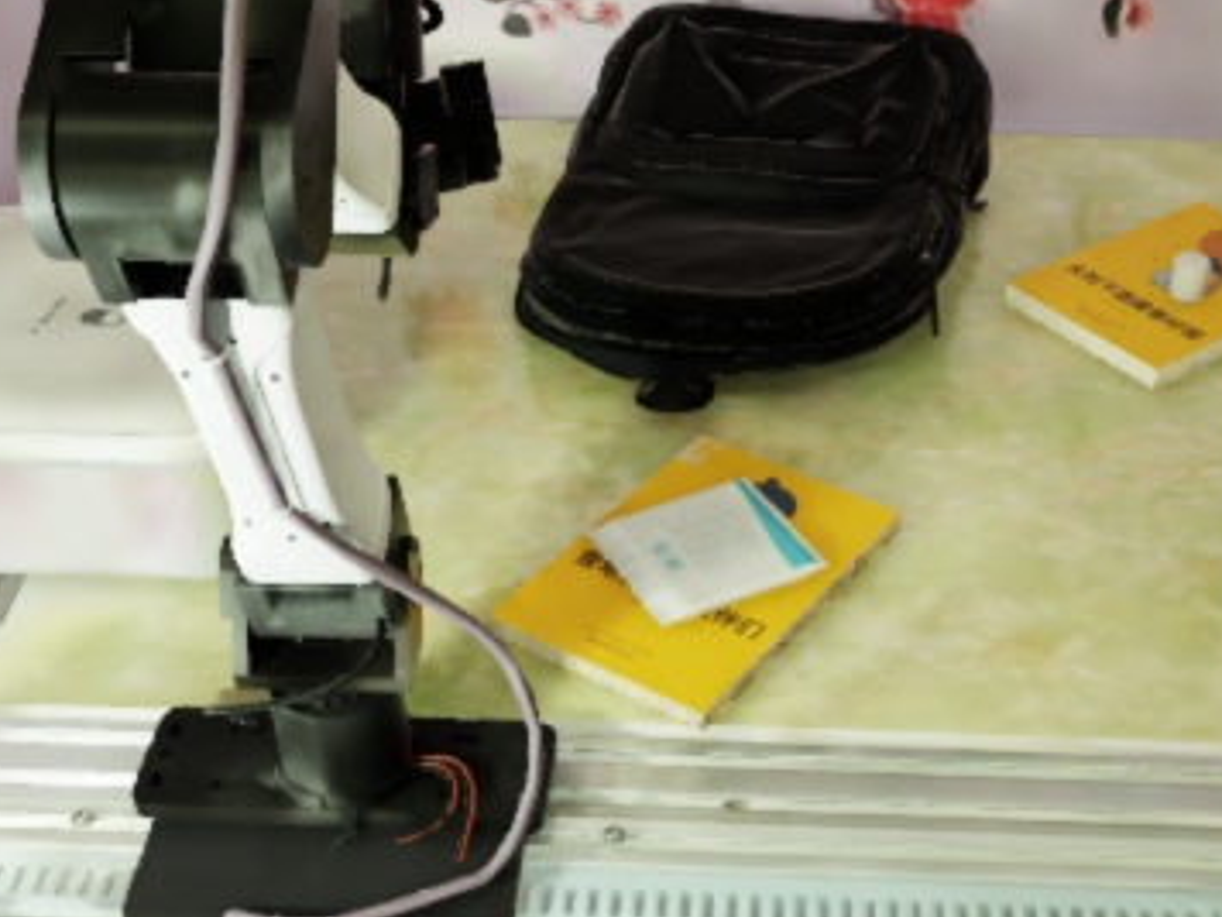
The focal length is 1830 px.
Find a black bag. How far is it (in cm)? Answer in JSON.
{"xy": [688, 245], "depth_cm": 120.3}
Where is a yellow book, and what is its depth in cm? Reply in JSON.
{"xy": [1096, 300], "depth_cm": 126.1}
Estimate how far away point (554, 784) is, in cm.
92.4
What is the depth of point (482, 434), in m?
1.15
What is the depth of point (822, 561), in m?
1.03
